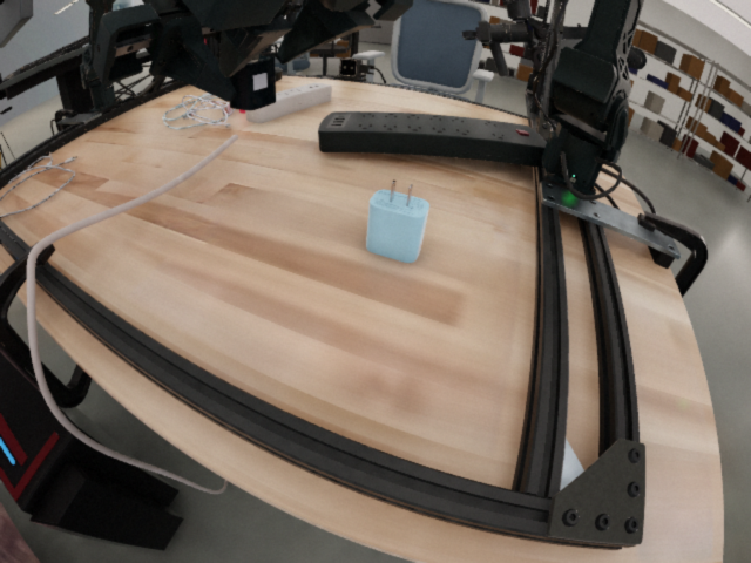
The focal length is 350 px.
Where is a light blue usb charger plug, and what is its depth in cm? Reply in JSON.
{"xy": [405, 219], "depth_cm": 24.0}
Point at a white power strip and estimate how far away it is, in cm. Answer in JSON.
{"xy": [296, 103], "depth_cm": 51.1}
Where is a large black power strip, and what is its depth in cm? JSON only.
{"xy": [477, 147], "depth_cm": 37.6}
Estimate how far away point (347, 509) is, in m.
0.140
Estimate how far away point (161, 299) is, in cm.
22.1
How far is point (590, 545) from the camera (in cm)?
11.6
